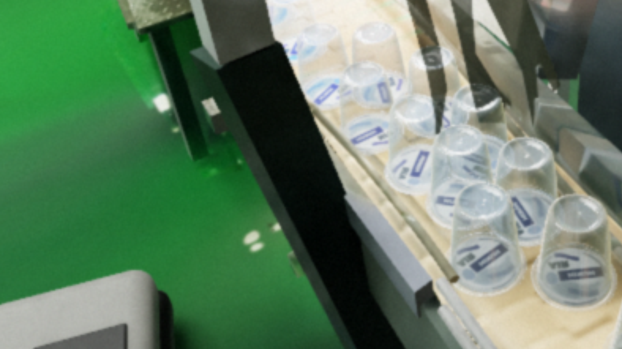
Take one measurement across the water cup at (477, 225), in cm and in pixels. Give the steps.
Real size ~ 9.4 cm
Opposite edges: (468, 186), (495, 296)
Apparent size = sqrt((495 - 468)**2 + (296 - 186)**2) = 113 px
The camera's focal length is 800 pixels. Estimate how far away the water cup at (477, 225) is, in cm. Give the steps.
Depth = focal length * real size / apparent size = 800 * 9.4 / 113 = 66.5 cm
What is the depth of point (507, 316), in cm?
62.6
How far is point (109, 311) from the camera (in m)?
1.349
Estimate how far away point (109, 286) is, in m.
1.392
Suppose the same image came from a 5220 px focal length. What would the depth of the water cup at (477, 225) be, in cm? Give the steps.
Depth = focal length * real size / apparent size = 5220 * 9.4 / 113 = 434.2 cm
